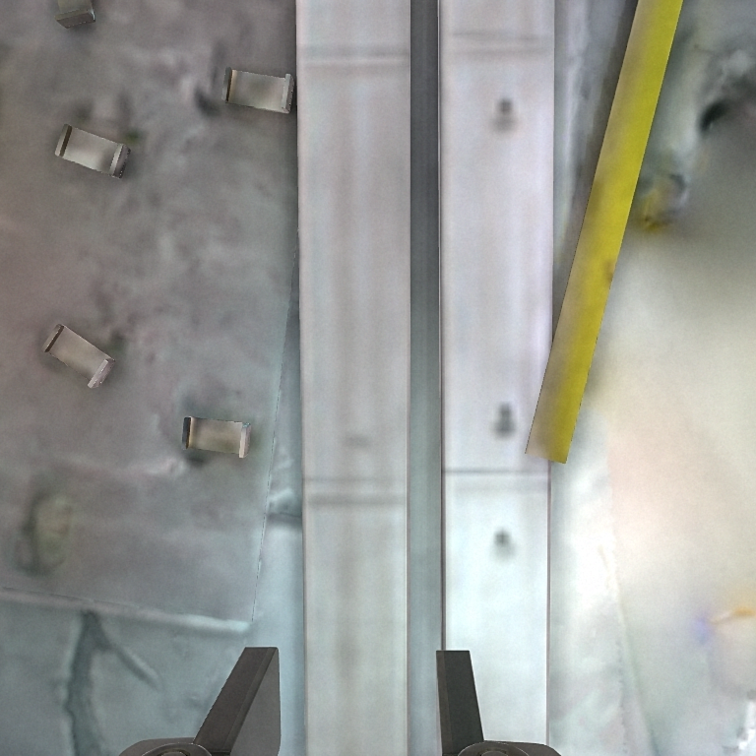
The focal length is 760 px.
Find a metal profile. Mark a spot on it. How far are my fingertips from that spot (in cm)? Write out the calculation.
Where the fingertips would meet: pixel (359, 695), depth ≈ 15.3 cm
Metal profile: pixel (345, 702), depth ≈ 18.5 cm
Forward = object depth - fingertip depth = 18.5 - 15.3 = 3.2 cm
Right of the fingertips ≈ -0.5 cm
Down from the fingertips ≈ 1.5 cm
Distance = sqrt(forward^2 + right^2 + down^2) = sqrt(3.2^2 + (-0.5)^2 + 1.5^2) = 3.6 cm
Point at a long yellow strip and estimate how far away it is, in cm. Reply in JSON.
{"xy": [609, 173], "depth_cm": 17.4}
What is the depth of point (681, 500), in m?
0.19
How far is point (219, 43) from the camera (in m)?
0.18
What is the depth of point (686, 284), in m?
0.18
